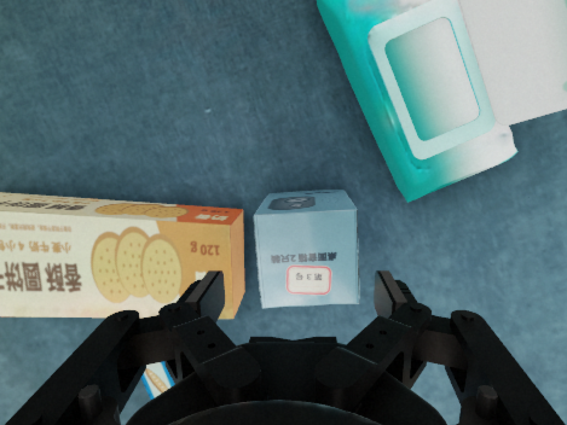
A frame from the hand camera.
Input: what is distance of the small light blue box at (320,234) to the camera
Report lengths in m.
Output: 0.217 m
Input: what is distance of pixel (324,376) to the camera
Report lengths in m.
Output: 0.082 m
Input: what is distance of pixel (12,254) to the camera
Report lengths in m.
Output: 0.275 m
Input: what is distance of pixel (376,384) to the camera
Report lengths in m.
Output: 0.089 m
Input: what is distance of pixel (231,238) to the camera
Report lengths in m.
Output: 0.262 m
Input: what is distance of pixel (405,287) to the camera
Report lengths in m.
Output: 0.155 m
